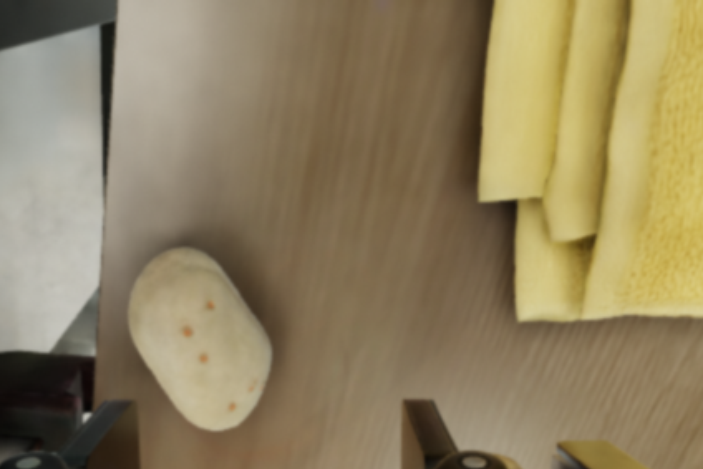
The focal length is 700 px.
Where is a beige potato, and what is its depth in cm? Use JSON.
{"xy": [174, 295], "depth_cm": 20.6}
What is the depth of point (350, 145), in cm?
21.5
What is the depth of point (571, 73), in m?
0.193
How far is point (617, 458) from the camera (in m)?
0.113
